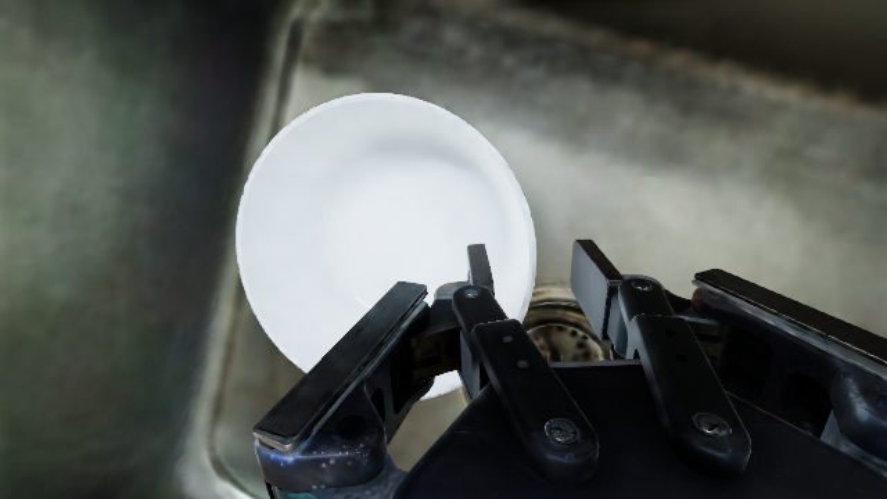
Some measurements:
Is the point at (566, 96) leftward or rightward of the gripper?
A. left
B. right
B
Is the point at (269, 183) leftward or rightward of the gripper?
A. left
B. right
A
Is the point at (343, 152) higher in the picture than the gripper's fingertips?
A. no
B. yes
B
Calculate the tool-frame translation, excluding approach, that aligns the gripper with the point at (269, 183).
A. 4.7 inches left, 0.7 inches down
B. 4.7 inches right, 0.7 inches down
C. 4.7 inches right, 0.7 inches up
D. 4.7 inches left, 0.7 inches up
D
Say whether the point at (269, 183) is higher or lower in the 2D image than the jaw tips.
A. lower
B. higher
B
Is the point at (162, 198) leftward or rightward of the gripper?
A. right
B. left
B
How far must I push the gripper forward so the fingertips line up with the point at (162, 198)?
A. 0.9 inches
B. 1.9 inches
B
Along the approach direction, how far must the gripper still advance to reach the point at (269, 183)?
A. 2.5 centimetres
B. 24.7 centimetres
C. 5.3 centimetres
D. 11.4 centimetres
C
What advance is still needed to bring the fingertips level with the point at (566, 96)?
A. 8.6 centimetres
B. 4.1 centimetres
A
